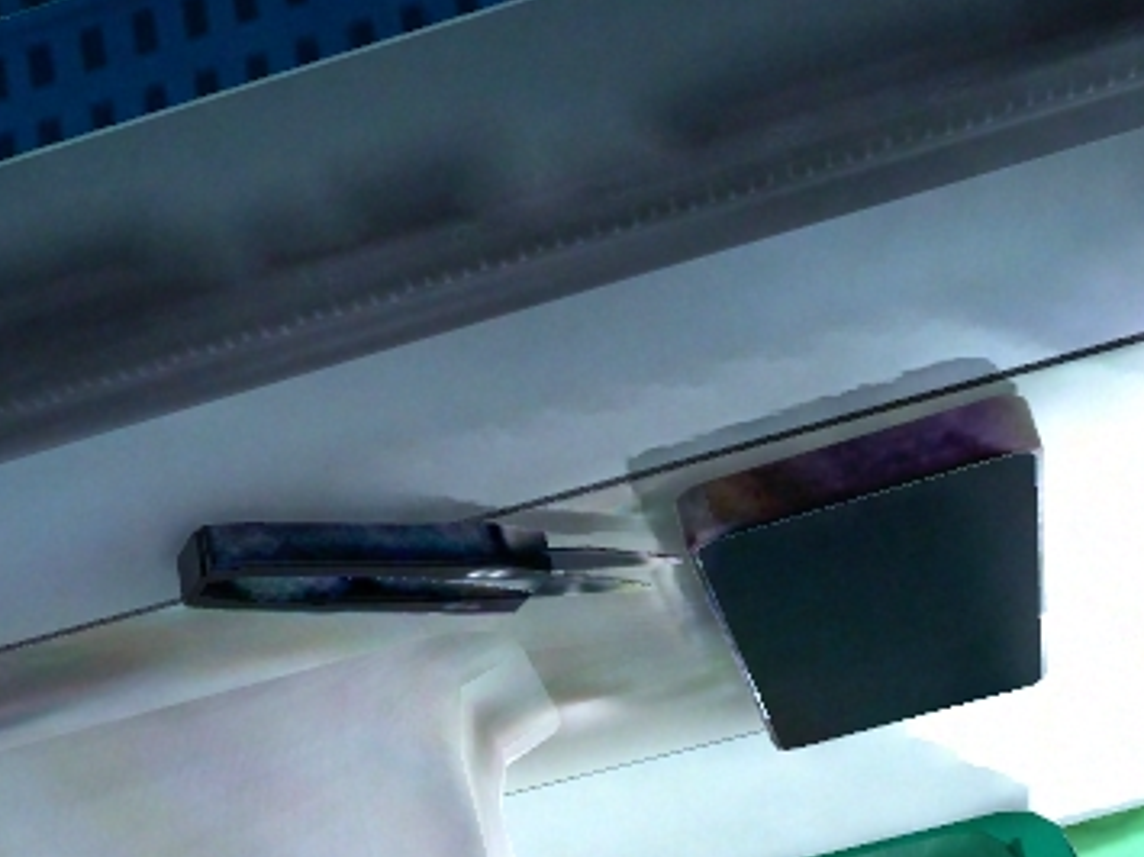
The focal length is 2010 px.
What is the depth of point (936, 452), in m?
0.402
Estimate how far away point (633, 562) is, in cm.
43.1
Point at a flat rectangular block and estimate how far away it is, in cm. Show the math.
Pixel: (910, 591)
Endpoints: (719, 628), (1043, 532)
Span in the image = √((1043 - 719)² + (628 - 532)²) = 338 px
True span ≈ 7.4 cm
Distance = focal length × true span / span in the image = 2010 × 7.4 / 338 = 44.0 cm
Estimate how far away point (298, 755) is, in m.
0.465
